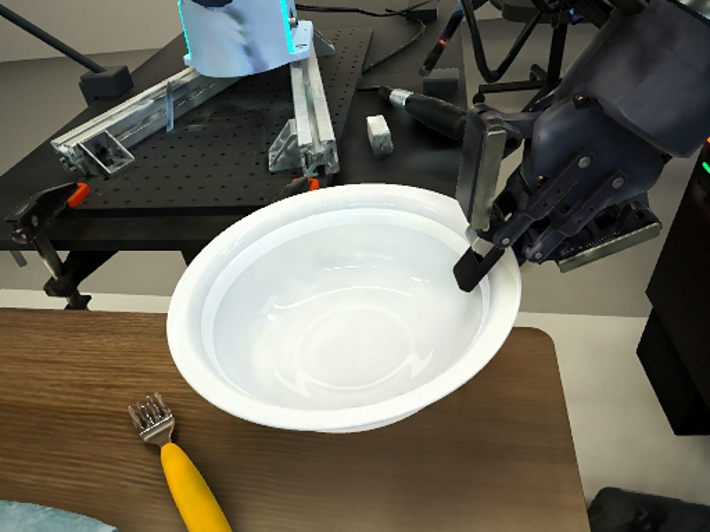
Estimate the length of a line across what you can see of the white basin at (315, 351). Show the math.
True size ≈ 20.2 cm
Opposite edges: (169, 308), (518, 308)
Size in the image = 518 - 169 = 349 px
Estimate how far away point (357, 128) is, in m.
0.674
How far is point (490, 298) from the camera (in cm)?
29.5
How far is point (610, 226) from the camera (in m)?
0.314
